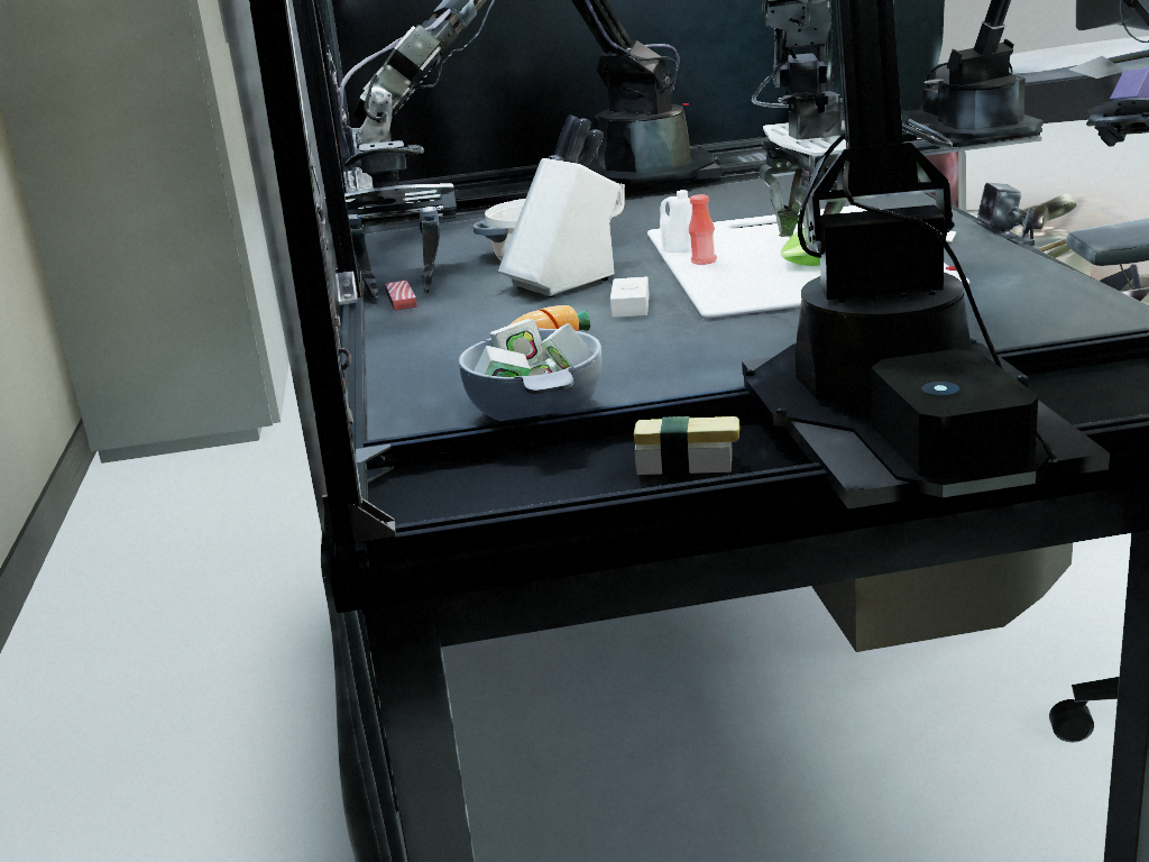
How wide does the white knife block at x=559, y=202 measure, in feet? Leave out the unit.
0.4
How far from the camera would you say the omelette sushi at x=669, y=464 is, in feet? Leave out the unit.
3.1
